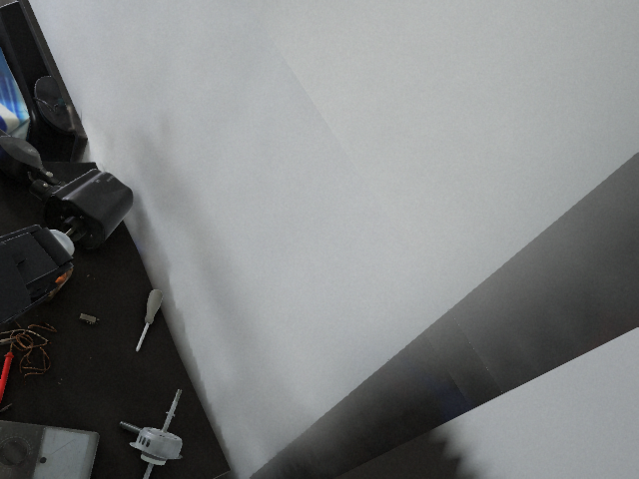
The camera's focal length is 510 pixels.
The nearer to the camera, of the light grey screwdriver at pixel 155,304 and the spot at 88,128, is the light grey screwdriver at pixel 155,304.
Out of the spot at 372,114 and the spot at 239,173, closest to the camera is the spot at 372,114.
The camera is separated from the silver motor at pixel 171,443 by 33.0 inches.
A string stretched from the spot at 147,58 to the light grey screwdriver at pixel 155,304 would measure 19.1 inches.
